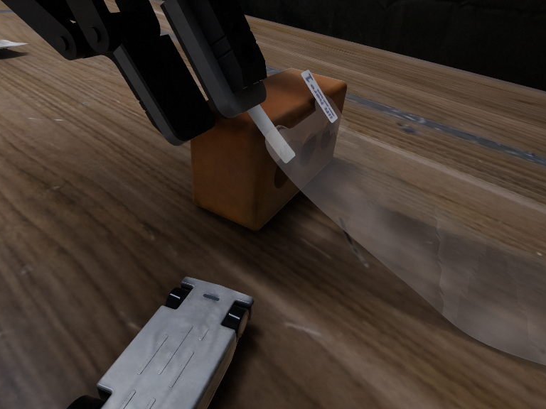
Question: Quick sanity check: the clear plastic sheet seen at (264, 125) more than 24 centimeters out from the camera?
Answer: Nope.

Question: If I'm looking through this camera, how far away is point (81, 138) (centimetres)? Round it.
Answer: Approx. 25 centimeters.

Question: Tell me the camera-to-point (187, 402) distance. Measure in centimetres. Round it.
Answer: Approx. 9 centimeters.

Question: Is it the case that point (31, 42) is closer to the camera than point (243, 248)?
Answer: Nope.

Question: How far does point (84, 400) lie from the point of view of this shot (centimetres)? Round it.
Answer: Approx. 9 centimeters.

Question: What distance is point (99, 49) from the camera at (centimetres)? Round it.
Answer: Approx. 13 centimeters.

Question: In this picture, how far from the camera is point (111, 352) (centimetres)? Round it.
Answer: Approx. 12 centimeters.

